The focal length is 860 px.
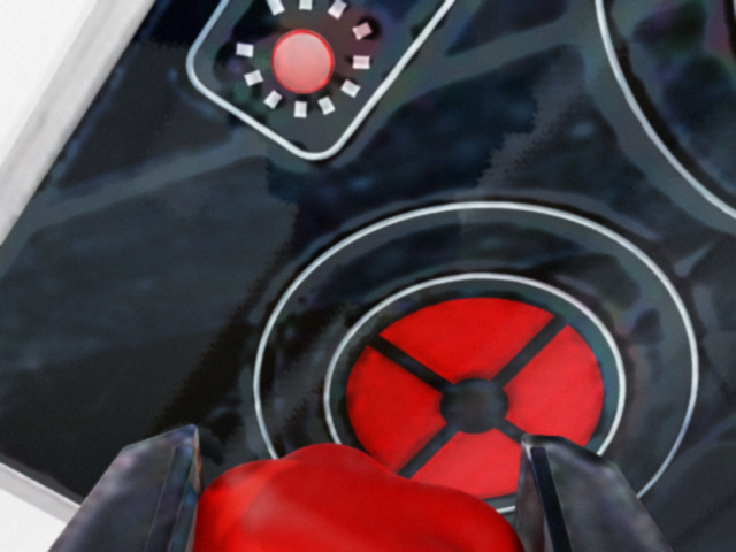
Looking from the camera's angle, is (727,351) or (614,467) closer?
(614,467)

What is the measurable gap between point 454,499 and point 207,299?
9.7cm

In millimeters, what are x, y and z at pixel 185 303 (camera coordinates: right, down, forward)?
(-39, 6, 185)

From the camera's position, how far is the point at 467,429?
0.199 m

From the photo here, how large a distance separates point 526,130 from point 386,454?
0.084 m

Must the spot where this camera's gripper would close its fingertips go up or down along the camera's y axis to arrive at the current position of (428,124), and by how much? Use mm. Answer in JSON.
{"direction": "up", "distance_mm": 61}

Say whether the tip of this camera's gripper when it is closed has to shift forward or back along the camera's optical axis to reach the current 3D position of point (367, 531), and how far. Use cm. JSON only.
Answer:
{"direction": "back", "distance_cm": 2.0}

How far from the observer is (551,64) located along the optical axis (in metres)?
0.160

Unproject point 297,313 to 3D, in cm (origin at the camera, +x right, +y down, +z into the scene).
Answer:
(-1.5, 0.8, 18.6)

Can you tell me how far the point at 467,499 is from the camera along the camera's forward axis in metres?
0.102

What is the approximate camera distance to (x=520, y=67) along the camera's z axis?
16.0cm

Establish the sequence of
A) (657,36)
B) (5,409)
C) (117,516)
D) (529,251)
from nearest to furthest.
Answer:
(117,516) → (657,36) → (529,251) → (5,409)

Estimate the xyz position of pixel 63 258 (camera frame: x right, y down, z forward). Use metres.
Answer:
(-0.064, -0.004, 0.181)

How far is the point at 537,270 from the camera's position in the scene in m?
0.180

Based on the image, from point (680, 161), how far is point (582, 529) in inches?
3.80

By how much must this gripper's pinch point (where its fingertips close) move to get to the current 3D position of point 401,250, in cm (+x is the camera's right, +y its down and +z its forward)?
(0.8, -3.7, 6.5)

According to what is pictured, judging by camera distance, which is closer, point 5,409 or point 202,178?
point 202,178

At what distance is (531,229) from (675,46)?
0.044 meters

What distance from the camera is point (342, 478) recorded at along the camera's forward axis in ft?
0.335

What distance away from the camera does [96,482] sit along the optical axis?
0.209 metres

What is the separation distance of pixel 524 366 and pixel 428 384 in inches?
0.86

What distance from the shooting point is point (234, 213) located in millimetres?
175

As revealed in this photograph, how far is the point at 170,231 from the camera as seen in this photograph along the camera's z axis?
17.7 centimetres

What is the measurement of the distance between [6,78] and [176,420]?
0.272 ft

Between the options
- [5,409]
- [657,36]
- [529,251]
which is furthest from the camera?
[5,409]

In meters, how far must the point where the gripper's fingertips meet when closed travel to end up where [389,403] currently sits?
0.083

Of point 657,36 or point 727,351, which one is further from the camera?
point 727,351
